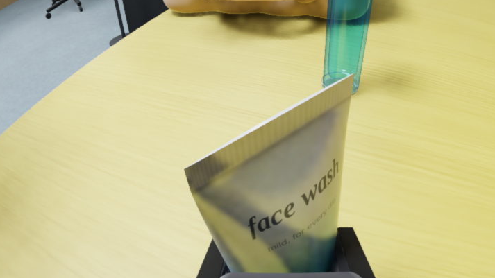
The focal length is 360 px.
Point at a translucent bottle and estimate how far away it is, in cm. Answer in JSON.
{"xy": [340, 44], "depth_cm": 28.5}
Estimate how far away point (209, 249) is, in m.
0.12
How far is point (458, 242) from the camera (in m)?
0.21
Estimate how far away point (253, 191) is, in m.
0.08
